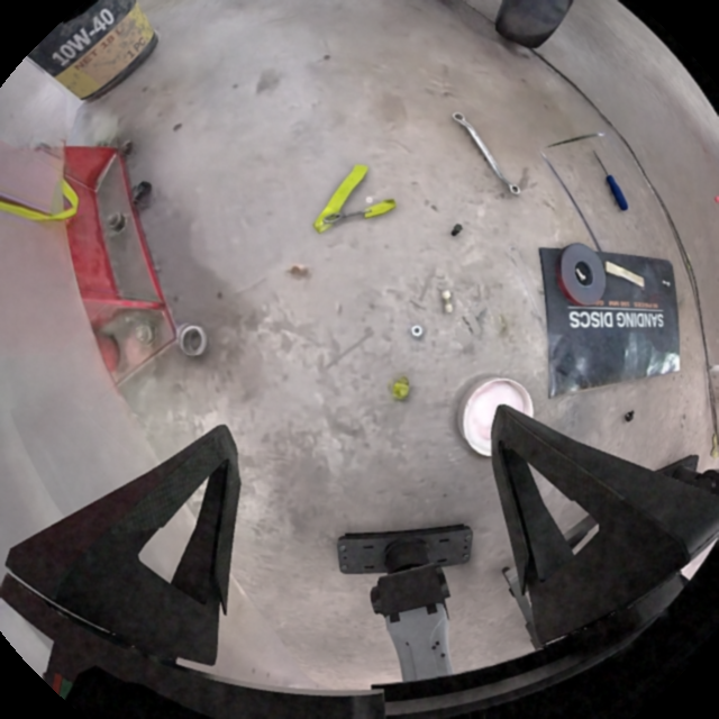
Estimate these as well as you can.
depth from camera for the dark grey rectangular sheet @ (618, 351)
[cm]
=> 38.9 centimeters.
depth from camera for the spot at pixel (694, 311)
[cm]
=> 38.6 centimeters.
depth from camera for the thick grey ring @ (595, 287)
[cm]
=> 37.0 centimeters.
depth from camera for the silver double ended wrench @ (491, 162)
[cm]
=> 37.6 centimeters.
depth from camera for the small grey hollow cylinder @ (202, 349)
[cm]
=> 38.7 centimeters.
